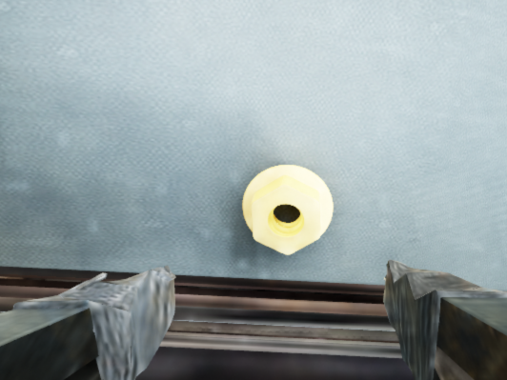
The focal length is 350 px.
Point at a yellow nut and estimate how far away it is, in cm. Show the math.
Location: (302, 187)
Opposite edges: (248, 226), (327, 187)
Apparent size = √((327 - 248)² + (226 - 187)²) = 88 px
Physical size ≈ 3.4 cm
Distance from the camera = focal length · physical size / apparent size = 350 · 3.4 / 88 = 13.5 cm
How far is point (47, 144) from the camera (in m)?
0.127
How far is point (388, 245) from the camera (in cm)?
13.9
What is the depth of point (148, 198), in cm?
13.4
